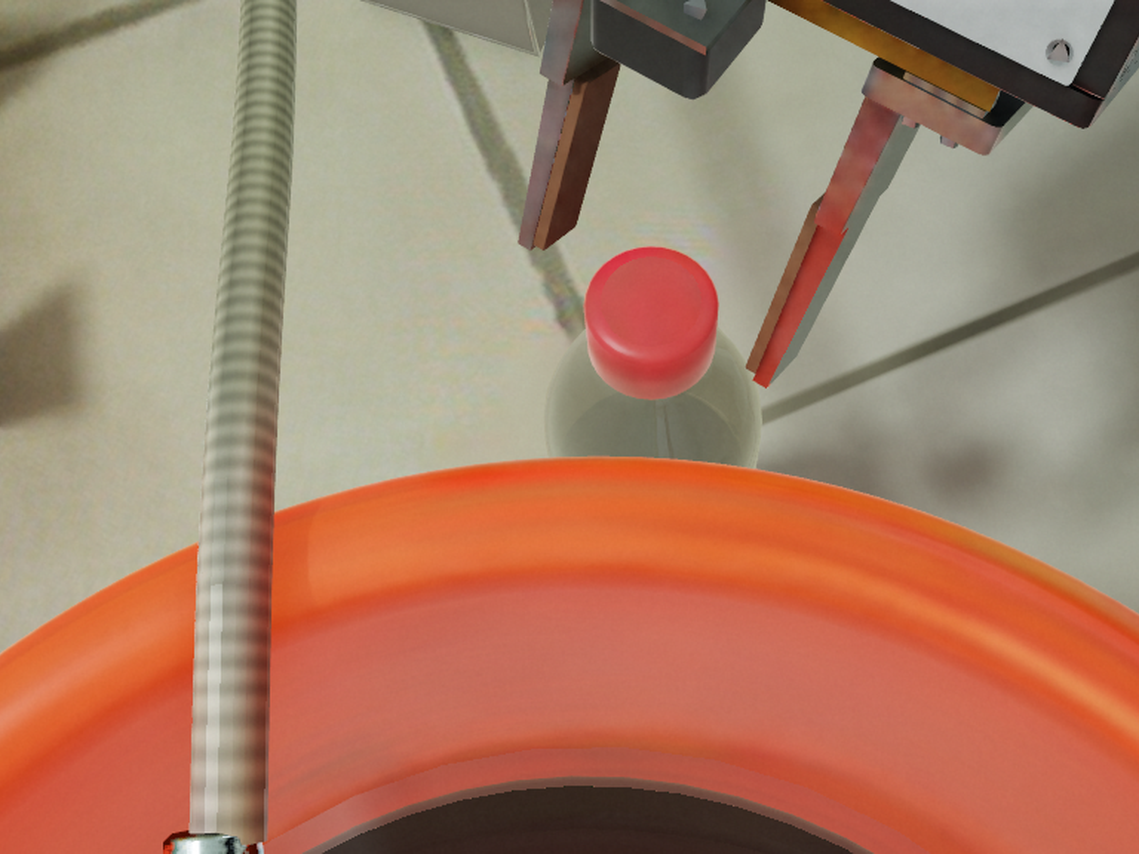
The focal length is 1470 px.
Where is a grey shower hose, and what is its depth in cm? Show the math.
Location: (246, 323)
Opposite edges: (206, 420), (277, 422)
Span in pixels = √((277 - 206)² + (422 - 420)²) = 71 px
Physical span ≈ 1.2 cm
Distance = focal length × physical span / span in pixels = 1470 × 1.2 / 71 = 24.8 cm
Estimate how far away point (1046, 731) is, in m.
0.253
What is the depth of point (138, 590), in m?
0.258
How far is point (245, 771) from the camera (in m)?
0.237
